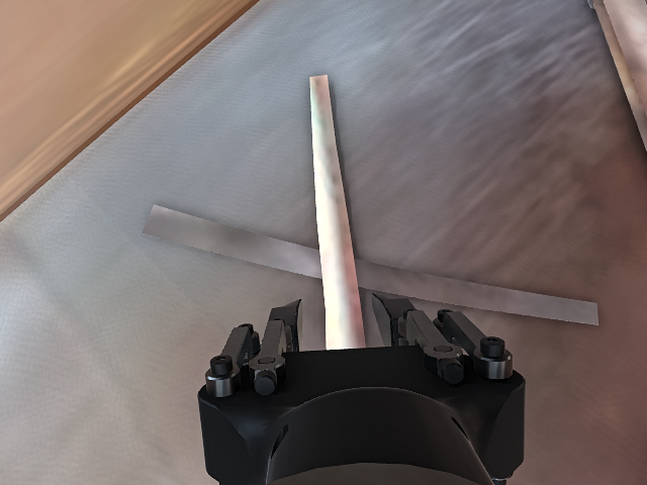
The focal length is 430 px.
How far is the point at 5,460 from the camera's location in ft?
0.725

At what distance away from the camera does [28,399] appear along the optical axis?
9.12 inches

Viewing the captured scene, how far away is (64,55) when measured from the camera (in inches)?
12.69

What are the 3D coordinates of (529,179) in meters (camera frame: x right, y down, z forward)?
(0.126, -0.039, 0.273)

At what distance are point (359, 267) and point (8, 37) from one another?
34.1 cm

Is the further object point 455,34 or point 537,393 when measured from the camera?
point 455,34

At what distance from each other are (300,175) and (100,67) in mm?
181

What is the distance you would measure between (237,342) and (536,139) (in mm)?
236

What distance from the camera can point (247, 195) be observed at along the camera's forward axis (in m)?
0.272

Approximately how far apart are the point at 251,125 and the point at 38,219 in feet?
0.502

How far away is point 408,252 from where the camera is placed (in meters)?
0.257

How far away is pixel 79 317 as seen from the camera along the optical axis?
0.247m

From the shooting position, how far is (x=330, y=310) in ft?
0.793

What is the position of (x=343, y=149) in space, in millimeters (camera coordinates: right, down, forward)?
(13, -61, 283)

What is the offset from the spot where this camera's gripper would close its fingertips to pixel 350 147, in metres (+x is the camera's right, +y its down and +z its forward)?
(0.010, -0.096, 0.043)

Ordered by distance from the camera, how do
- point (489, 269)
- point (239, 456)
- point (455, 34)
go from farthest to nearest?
point (455, 34) > point (489, 269) > point (239, 456)

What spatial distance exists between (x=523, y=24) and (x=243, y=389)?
0.322 meters

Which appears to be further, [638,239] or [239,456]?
[638,239]

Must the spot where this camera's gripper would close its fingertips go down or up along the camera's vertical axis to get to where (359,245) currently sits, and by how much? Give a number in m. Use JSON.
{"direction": "up", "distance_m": 0.032}

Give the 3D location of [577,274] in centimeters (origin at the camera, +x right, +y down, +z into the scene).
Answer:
(14.3, 1.8, 25.1)

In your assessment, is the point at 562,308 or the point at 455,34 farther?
the point at 455,34

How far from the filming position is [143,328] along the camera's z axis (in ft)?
0.799

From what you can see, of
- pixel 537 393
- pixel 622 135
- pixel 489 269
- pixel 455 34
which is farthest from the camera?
pixel 455 34

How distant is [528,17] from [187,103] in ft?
0.825

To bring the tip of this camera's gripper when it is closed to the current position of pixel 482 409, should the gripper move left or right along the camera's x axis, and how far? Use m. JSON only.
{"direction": "right", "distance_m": 0.033}

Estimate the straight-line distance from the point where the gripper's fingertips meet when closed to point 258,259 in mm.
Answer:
54

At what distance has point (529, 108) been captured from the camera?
291mm
